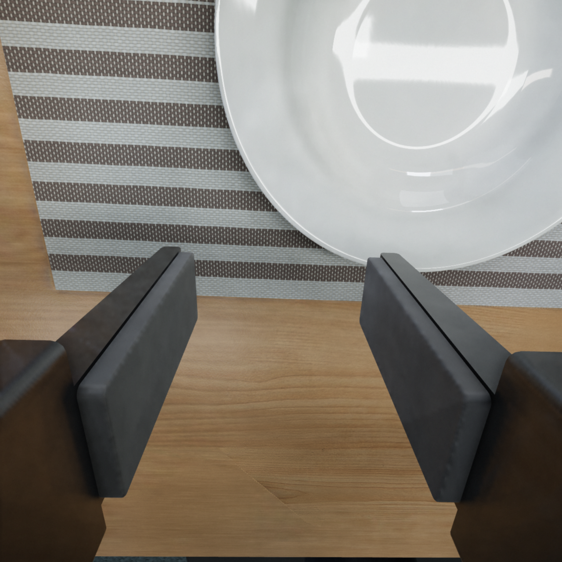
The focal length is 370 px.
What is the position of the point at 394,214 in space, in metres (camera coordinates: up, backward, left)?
(0.036, -0.201, -0.062)

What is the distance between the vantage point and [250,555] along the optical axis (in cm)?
36.9

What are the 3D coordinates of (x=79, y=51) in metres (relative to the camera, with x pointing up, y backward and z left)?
(0.118, -0.190, 0.104)

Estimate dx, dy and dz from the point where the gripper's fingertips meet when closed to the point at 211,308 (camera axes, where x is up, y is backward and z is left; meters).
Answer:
(-0.018, -0.167, 0.048)

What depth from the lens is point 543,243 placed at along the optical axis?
23.8 centimetres

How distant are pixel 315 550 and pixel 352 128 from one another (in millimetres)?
389

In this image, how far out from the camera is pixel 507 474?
3.8 cm

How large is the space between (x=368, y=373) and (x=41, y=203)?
9.76 inches

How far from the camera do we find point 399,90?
0.640ft

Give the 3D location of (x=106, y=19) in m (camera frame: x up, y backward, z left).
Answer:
(0.131, -0.184, 0.087)

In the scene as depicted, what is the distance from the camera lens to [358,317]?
26.0 cm

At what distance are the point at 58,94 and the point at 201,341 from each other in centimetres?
17.1

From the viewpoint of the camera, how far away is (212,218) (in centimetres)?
22.7

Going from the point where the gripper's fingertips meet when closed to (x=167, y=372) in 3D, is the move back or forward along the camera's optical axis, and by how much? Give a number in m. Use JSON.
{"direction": "back", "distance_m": 0.023}

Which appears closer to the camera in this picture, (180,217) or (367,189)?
(367,189)

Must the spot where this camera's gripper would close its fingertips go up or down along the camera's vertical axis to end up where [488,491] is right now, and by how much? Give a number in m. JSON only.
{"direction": "down", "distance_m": 0.022}

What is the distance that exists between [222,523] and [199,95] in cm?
36.2

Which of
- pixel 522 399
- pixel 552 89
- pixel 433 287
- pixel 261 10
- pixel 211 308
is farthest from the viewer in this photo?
pixel 211 308

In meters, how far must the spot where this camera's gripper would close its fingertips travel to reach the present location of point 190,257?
0.022

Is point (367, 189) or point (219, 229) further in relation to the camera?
point (219, 229)

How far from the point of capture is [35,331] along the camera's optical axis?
259 mm

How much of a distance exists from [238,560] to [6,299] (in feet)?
2.380

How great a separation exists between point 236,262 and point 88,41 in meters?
0.140

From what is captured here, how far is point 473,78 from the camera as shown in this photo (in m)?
0.194

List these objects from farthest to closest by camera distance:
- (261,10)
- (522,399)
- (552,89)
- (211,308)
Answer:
(211,308)
(552,89)
(261,10)
(522,399)

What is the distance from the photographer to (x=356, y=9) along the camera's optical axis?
0.179 meters

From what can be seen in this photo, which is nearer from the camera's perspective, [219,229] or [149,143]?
[149,143]
